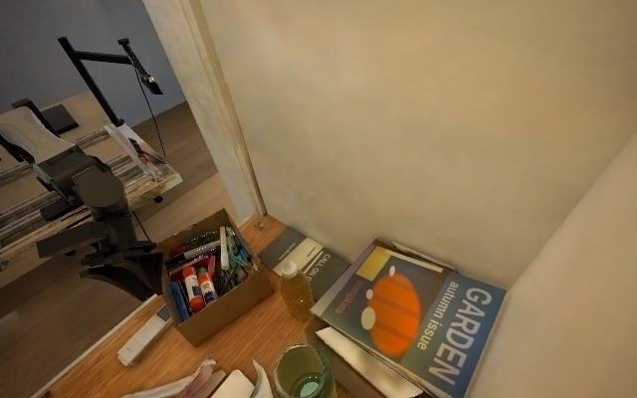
Range to the amber plastic bottle @ [296, 307]? -> approximately 580 mm
Report the depth value at the magazine @ [425, 313]. -> approximately 433 mm
Which is nearer to the camera, would you say: the white remote control @ [138, 342] or the green glass jar @ [301, 360]? -> the green glass jar
What distance separates the spot at pixel [536, 156] from the camera? -> approximately 308 mm
